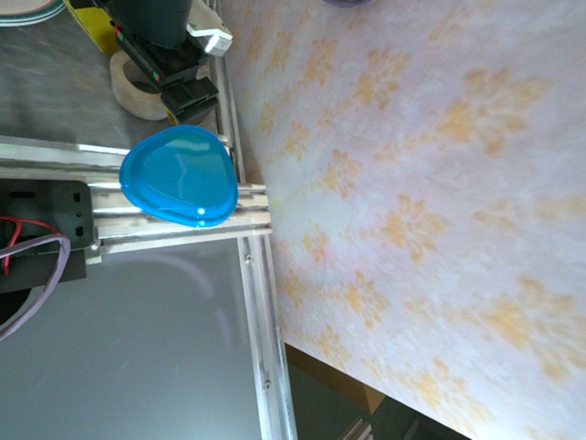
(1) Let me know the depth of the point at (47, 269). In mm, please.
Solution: 187
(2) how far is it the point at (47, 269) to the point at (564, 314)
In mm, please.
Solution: 393
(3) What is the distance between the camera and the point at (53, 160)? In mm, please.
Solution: 220
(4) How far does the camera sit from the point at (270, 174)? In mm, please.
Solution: 352
